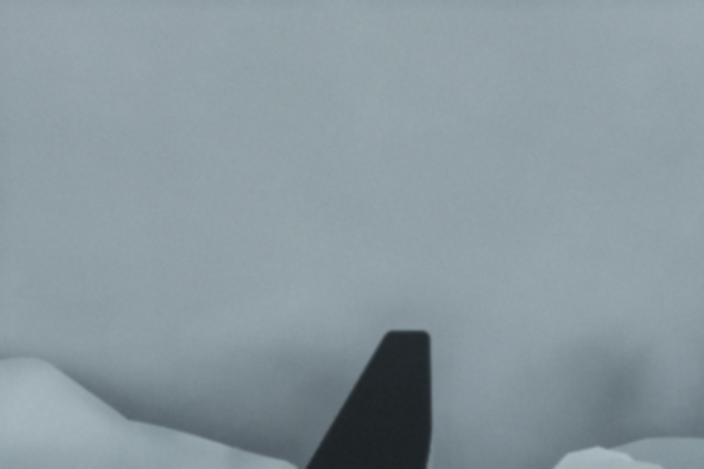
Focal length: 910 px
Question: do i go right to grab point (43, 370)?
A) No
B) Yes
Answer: A

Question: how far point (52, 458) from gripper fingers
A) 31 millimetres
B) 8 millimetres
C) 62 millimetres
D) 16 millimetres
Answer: C

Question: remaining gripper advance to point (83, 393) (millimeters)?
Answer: 16 millimetres

